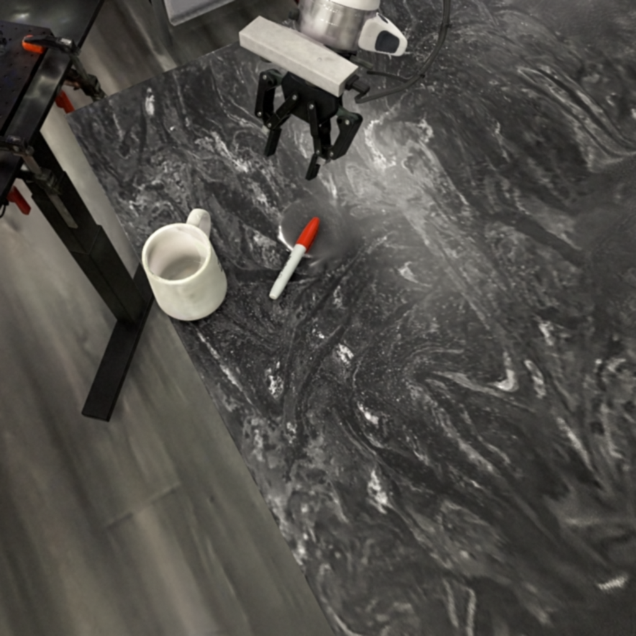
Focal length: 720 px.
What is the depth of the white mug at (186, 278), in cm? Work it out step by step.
True size ≈ 13.2 cm
Opposite edges: (172, 224), (197, 319)
Size in the image = √((197 − 172)² + (319 − 224)²) = 98 px
Distance from the camera = focal length × true size ÷ size in the image = 720 × 13.2 ÷ 98 = 97.0 cm
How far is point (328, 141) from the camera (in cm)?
91.2
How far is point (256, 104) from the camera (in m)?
0.915
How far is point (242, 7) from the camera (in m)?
2.579
